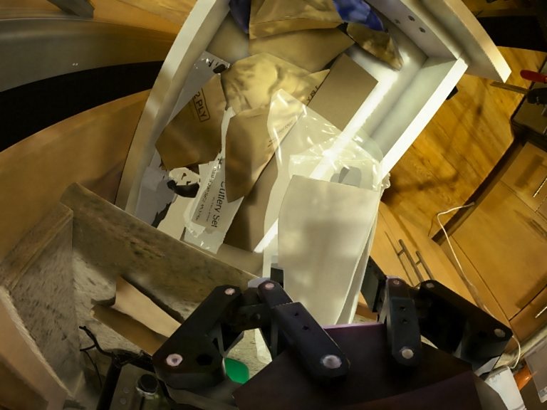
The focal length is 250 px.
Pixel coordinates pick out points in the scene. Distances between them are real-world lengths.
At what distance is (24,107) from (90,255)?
160mm

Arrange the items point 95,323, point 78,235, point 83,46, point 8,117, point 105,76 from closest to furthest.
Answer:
point 8,117 → point 83,46 → point 78,235 → point 105,76 → point 95,323

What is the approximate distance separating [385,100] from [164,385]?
31.6cm

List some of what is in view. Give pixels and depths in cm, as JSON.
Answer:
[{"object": "white wrapped utensils", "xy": [327, 186], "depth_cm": 11.4}, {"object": "brown napkin", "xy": [201, 132], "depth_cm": 26.1}, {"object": "brown paper napkins", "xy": [137, 325], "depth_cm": 25.0}, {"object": "printed cutlery packet", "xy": [212, 231], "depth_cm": 31.9}]

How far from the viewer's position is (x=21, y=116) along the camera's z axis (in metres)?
0.12

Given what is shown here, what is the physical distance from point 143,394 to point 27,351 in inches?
7.50

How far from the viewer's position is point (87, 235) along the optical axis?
199 millimetres

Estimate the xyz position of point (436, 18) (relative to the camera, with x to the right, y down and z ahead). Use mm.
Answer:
(155, -176, 159)

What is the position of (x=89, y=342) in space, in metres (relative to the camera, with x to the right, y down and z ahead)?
(-0.351, 0.263, 0.345)

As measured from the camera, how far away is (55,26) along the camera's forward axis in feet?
0.37

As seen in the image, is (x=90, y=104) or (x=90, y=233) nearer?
(x=90, y=233)

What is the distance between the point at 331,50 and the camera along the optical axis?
0.22 metres

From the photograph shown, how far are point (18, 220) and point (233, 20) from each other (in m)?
0.27

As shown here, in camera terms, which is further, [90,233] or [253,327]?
[90,233]

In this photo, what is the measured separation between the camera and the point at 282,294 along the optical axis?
110mm

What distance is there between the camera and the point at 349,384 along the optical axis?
61 mm

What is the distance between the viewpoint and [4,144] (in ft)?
0.38

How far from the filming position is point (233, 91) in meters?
0.24
